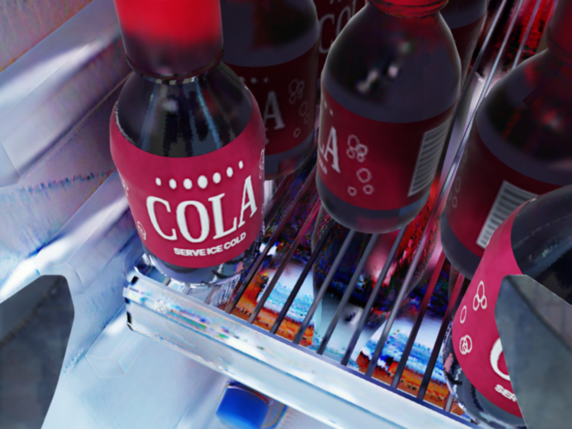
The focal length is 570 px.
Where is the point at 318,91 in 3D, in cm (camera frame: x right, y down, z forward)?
(1.6, -6.2, 28.9)

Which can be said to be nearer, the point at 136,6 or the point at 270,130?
the point at 136,6

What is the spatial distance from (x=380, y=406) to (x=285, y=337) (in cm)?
18.2

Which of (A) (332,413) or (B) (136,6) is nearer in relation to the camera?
(B) (136,6)

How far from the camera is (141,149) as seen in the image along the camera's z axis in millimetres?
169

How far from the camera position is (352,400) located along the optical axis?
0.647 ft

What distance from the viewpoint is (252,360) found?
212mm

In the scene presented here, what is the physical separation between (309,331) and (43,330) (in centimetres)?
29.1

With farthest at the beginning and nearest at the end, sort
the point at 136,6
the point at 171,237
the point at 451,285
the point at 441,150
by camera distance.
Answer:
the point at 451,285 → the point at 441,150 → the point at 171,237 → the point at 136,6

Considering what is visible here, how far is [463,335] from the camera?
17.9 cm

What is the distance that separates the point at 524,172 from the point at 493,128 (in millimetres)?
17

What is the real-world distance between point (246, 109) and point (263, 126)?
0.57 inches

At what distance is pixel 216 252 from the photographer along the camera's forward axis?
0.678 feet

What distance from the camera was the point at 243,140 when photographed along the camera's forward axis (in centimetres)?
17.5

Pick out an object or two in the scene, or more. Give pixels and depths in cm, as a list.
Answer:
- red capped cola bottle [213,179]: 17.4 cm

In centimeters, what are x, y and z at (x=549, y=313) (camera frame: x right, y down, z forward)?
(4.3, 1.6, 9.3)

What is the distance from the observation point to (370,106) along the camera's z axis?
0.193m

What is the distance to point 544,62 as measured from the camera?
17.2 centimetres
